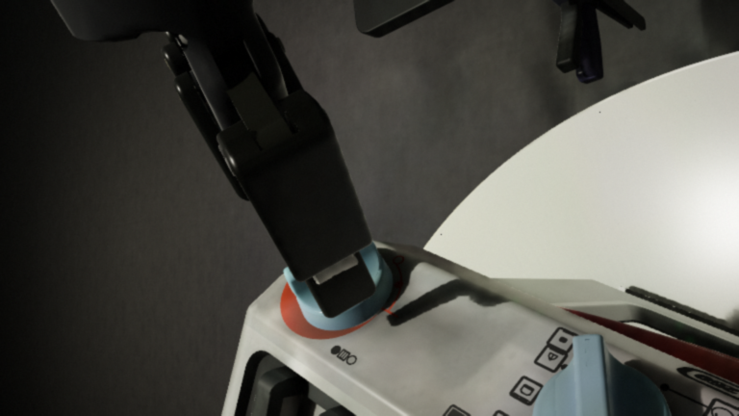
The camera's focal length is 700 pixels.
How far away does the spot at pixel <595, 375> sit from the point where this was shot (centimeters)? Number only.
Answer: 20.0
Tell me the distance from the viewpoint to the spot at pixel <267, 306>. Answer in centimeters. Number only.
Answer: 30.3
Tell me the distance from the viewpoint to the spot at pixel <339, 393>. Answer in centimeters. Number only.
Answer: 26.4
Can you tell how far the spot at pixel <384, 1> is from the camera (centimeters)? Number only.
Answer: 71.0
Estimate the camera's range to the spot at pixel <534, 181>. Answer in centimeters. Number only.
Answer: 62.9
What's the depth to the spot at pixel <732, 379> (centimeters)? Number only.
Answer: 25.7
